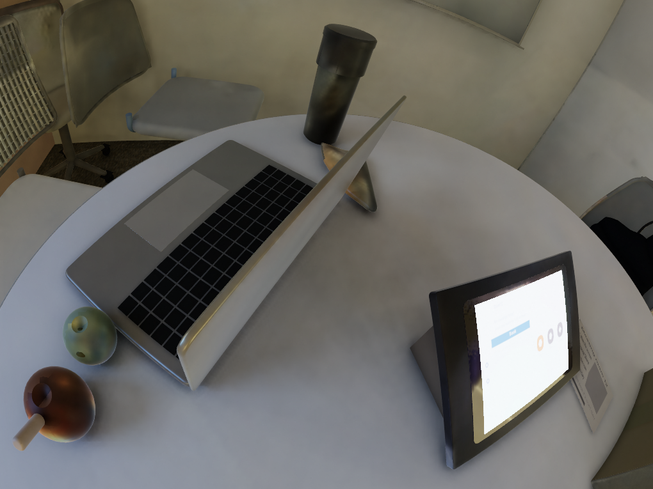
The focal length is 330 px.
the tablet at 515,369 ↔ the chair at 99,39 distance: 57.5 in
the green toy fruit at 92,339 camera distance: 9.3 in
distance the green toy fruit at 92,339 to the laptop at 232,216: 9.2 in
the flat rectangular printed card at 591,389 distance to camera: 15.1 in
